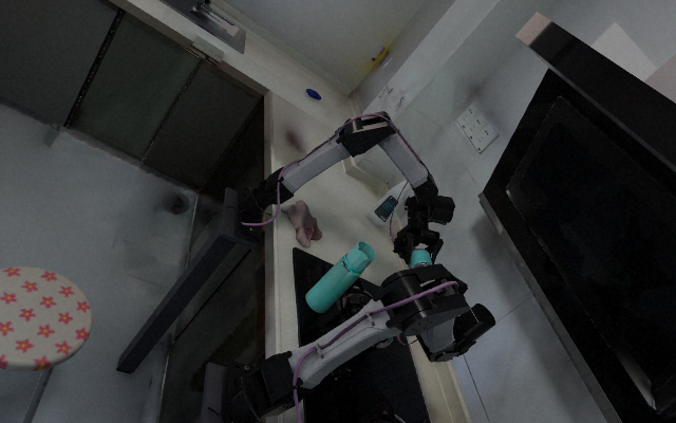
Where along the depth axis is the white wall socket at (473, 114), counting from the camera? 6.1 ft
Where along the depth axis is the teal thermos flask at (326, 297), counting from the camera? 4.1 ft
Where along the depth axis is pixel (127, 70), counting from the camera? 7.0 ft
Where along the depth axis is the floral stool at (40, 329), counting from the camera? 3.8 ft
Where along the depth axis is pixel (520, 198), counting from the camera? 4.2 ft
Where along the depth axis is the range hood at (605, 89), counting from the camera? 2.9 ft
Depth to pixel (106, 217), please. 6.9 ft
